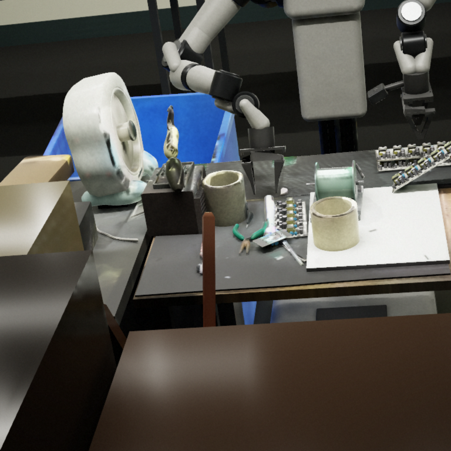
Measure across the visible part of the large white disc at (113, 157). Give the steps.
Physical size ~ 30.6 cm
Edges: (92, 76), (126, 206)
Size in pixels = sqrt((126 - 92)**2 + (206 - 76)**2) = 134 px
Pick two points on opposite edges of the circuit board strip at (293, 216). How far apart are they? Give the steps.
Physical size ~ 6.9 cm
Edges: (274, 218), (306, 216)
Size in pixels = sqrt((306 - 274)**2 + (218 - 216)**2) = 32 px
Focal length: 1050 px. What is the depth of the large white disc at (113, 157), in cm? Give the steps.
Depth = focal length * physical size / size in pixels = 1050 * 30.6 / 134 = 239.8 cm
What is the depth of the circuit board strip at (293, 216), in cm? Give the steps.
Depth = focal length * physical size / size in pixels = 1050 * 6.9 / 32 = 226.4 cm
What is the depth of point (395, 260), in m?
2.013
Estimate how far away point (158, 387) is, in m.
1.298
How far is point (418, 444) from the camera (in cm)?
113.5
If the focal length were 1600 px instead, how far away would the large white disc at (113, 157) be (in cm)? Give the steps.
Depth = focal length * physical size / size in pixels = 1600 * 30.6 / 134 = 365.4 cm
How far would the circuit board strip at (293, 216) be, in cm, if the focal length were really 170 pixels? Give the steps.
Depth = focal length * physical size / size in pixels = 170 * 6.9 / 32 = 36.7 cm
